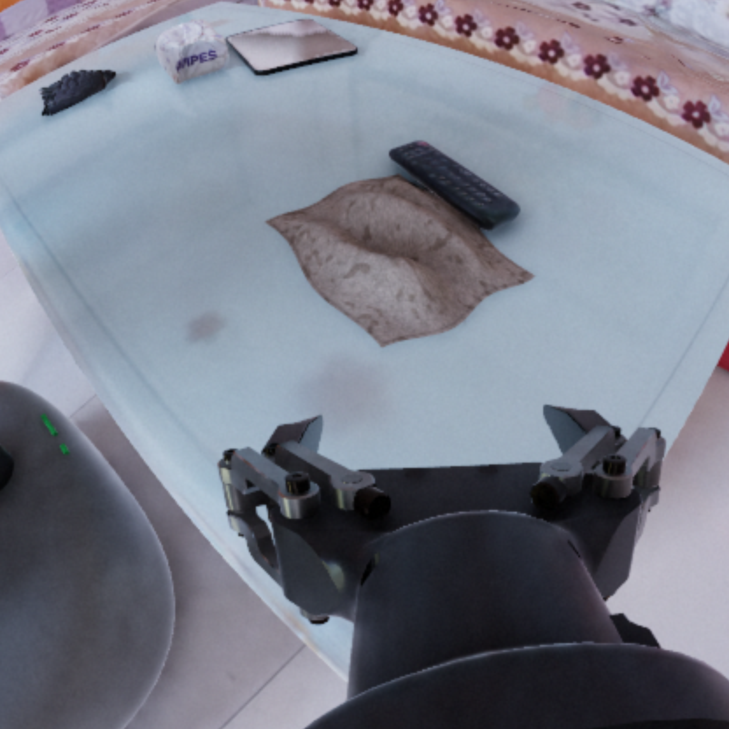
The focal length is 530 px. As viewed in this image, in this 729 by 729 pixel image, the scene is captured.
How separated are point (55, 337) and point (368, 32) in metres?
0.878

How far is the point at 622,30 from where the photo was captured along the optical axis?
3.244 ft

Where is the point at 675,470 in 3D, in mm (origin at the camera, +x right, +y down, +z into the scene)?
(506, 174, 749)

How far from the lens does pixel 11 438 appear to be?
1.858 ft

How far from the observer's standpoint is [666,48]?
0.910 m

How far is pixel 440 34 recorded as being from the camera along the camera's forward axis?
1.106 m

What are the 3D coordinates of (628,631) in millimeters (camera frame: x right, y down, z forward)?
(39, 41, 66)

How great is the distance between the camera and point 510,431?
1.071 feet

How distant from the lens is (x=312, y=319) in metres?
0.396

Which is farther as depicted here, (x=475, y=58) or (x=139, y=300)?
(x=475, y=58)

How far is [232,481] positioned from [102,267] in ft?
1.278

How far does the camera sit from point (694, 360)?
0.350 m

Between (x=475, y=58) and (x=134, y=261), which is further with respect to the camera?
(x=475, y=58)

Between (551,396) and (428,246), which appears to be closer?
(551,396)

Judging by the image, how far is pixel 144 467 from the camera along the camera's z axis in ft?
2.711

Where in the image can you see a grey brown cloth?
[395,235]

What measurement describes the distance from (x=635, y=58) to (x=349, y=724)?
3.786ft

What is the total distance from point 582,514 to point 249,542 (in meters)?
0.099
